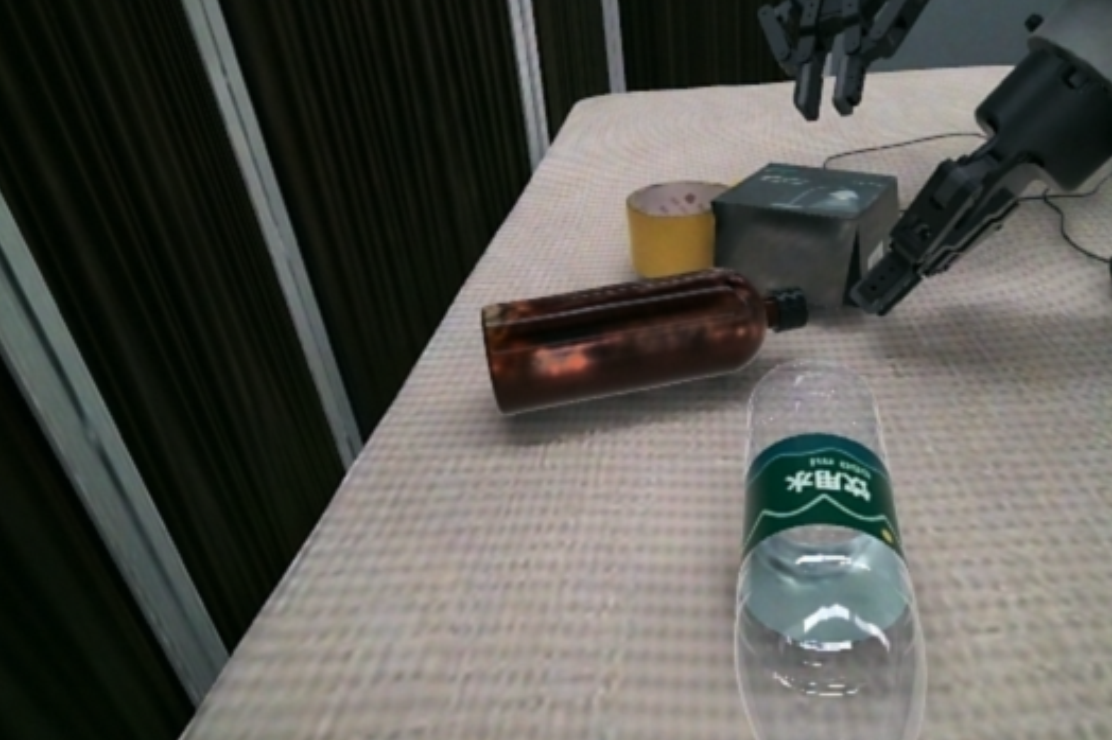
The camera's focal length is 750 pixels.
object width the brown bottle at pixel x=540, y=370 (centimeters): 6.4
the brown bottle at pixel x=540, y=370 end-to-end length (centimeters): 17.4
